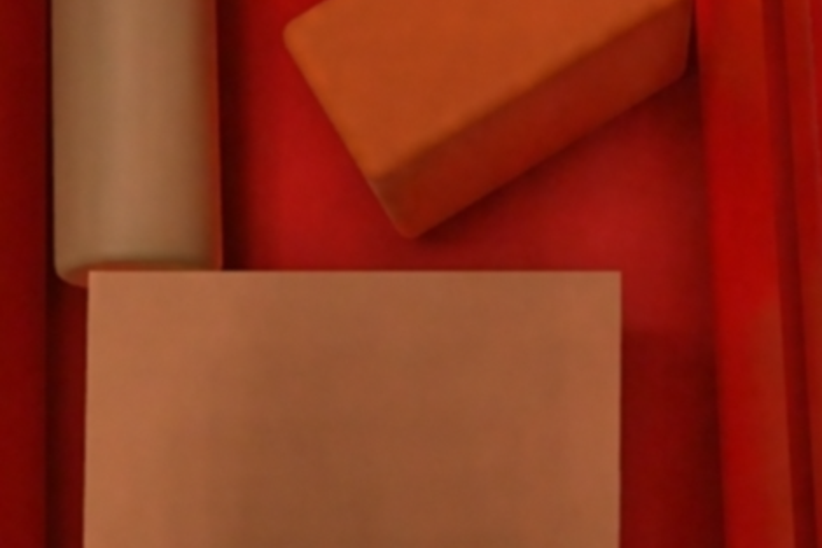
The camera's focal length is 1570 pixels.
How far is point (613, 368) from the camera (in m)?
0.173
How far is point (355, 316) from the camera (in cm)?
17.6
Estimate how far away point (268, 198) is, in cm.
21.1
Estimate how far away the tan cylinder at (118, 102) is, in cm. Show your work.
Actual size ~ 2.1 cm
Opposite edges: (52, 103), (218, 101)
Size in pixels = sqrt((218 - 52)**2 + (103 - 101)**2) = 166 px
Depth = focal length * actual size / size in pixels = 1570 * 2.1 / 166 = 19.9 cm
